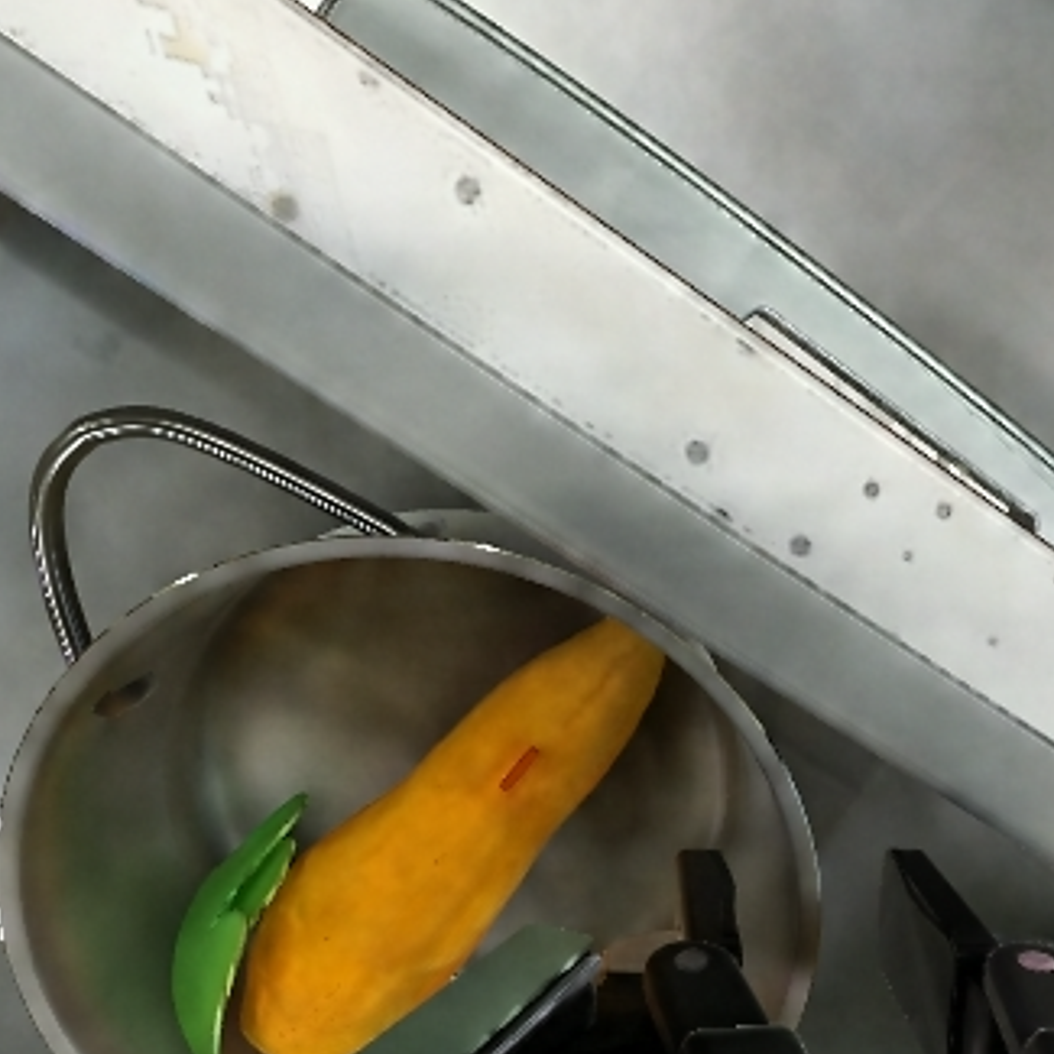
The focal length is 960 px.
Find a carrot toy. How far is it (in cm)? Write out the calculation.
Location: (410, 861)
Edge pixels: (182, 1031), (661, 672)
Size in pixels = sqrt((661 - 182)^2 + (1031 - 672)^2) = 599 px
Real size ≈ 11.1 cm
Depth = focal length * real size / size in pixels = 960 * 11.1 / 599 = 17.8 cm
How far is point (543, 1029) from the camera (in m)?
0.11
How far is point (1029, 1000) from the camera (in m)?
0.11
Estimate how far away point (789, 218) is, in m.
0.64
